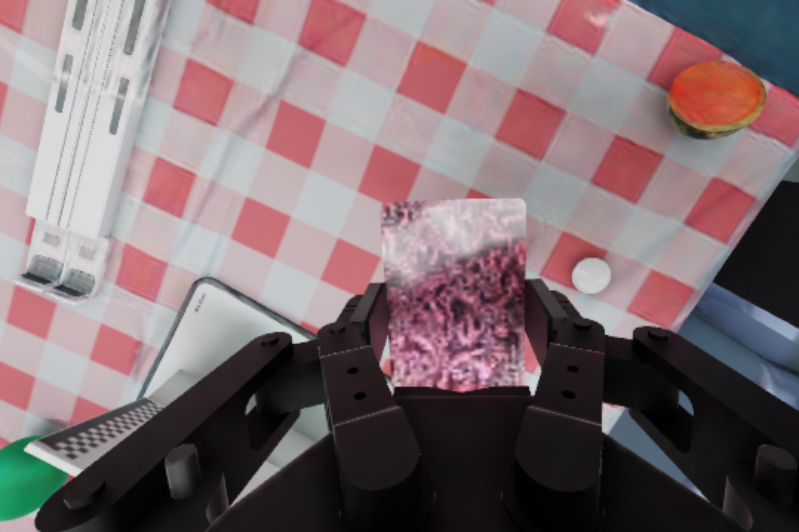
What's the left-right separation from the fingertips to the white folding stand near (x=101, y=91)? Left: 261 millimeters
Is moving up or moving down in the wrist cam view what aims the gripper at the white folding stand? Up
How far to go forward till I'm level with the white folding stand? 134 millimeters
